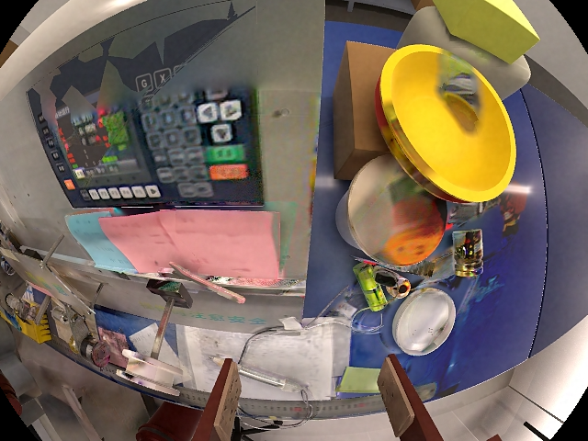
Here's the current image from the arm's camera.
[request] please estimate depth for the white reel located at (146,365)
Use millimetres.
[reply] 113 mm.
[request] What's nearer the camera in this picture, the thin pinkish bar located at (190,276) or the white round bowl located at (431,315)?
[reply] The thin pinkish bar.
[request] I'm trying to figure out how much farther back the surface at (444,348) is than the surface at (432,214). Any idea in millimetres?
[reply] 99 mm.
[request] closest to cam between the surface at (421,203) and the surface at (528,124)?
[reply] The surface at (421,203).
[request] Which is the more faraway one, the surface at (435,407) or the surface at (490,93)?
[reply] The surface at (435,407).
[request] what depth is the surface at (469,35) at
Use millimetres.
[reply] 145 mm.
